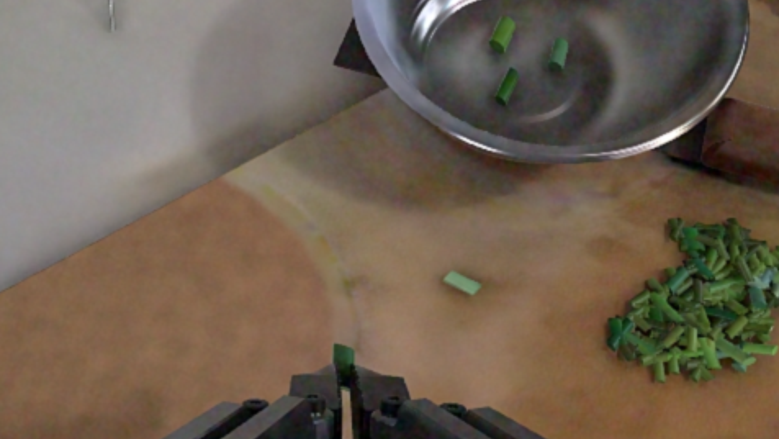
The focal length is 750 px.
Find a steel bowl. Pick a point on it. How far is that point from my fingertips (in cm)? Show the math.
Where the fingertips would meet: pixel (343, 371), depth ≈ 24.0 cm
Steel bowl: pixel (625, 56), depth ≈ 36.4 cm
Ahead = object depth − fingertip depth = 36.4 − 24.0 = 12.4 cm
Right of the fingertips ≈ 14.2 cm
Down from the fingertips ≈ -13.7 cm
Total distance = √(ahead² + right² + down²) = √(12.4² + 14.2² + (-13.7)²) = 23.3 cm
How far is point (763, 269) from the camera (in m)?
0.325
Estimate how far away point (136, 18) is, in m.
0.427
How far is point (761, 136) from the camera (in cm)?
33.1
